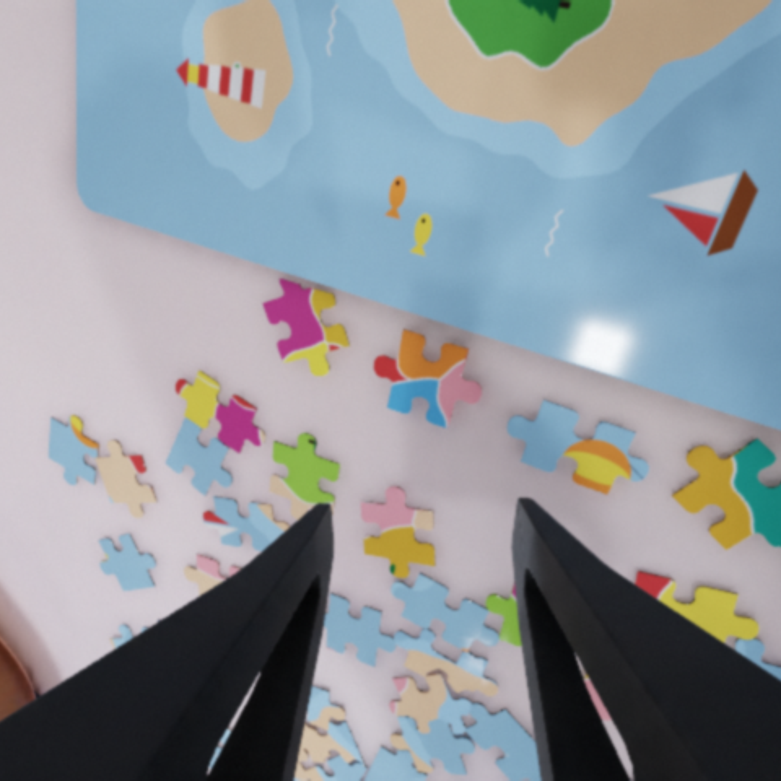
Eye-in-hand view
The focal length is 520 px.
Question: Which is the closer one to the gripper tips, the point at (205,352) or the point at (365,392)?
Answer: The point at (365,392).

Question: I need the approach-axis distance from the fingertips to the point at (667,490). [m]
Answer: Estimated 0.033 meters.

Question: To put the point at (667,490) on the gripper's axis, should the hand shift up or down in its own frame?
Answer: It's down.

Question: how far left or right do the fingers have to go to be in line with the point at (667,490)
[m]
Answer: 0.071 meters to the right, approximately.

